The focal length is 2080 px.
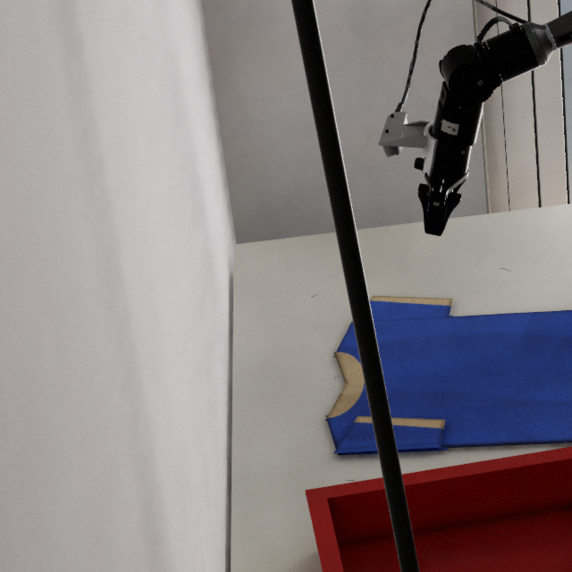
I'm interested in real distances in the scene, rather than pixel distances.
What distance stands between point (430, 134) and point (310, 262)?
332 mm

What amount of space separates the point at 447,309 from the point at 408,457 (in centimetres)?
31.9

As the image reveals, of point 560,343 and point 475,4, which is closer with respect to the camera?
point 560,343

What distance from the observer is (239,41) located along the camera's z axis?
2.94 meters

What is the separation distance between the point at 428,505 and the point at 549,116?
993mm

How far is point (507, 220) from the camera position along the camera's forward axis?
115.16 inches

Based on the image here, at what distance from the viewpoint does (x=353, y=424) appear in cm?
252.5

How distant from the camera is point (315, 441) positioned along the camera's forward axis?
2.52 meters

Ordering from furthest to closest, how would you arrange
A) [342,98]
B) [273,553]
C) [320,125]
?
1. [342,98]
2. [273,553]
3. [320,125]

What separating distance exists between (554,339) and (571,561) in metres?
0.44

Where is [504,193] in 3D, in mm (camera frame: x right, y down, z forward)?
(339, -143, 3224)

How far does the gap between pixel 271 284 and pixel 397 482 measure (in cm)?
93.8

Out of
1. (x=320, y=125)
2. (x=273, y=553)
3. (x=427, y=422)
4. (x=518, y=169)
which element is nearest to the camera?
(x=320, y=125)

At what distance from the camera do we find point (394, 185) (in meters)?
3.07

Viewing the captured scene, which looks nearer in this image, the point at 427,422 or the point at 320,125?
the point at 320,125

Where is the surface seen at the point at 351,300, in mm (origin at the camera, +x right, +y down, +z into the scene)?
(58, 13, 1831)

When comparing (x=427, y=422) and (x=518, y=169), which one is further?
(x=518, y=169)

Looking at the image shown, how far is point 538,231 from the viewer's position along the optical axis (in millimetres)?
2888

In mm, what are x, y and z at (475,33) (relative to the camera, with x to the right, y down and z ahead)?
(267, -357, 2944)

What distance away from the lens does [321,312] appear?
2772 millimetres

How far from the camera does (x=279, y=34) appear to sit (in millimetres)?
2940

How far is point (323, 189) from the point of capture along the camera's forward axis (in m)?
3.07

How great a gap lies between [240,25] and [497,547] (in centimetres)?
95.6
